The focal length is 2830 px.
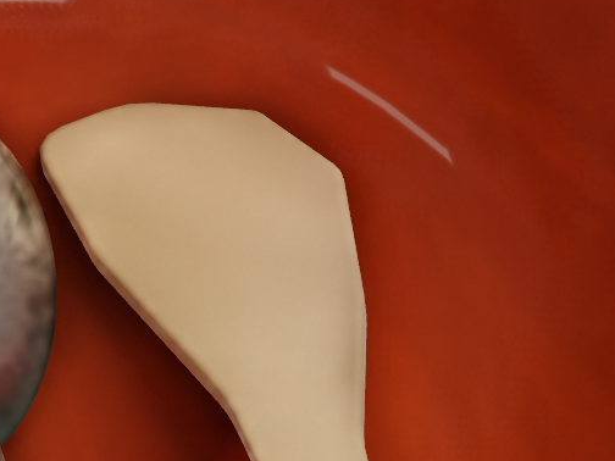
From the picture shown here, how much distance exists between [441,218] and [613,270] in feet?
0.08

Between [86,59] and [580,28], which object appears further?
[86,59]

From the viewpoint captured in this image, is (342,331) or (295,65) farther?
(295,65)

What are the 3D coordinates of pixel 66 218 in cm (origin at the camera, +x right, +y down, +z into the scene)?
(-2.9, -0.1, 33.9)

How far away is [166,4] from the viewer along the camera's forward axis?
1.116 feet

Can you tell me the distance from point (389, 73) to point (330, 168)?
0.01 m

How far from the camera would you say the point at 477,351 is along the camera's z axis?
333 mm

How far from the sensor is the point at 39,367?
0.33 m

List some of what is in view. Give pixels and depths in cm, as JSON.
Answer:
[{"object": "wooden utensil", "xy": [197, 222], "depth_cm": 32.7}]

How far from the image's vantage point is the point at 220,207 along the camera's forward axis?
0.33 meters

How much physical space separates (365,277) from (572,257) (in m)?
0.03

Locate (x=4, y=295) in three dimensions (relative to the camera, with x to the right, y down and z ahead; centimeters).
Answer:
(-3.6, 0.8, 33.3)

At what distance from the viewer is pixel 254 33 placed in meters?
0.34

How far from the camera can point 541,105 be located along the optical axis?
1.076 ft

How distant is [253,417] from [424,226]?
0.04 meters

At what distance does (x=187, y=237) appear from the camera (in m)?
0.33

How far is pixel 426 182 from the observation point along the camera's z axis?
0.34 m
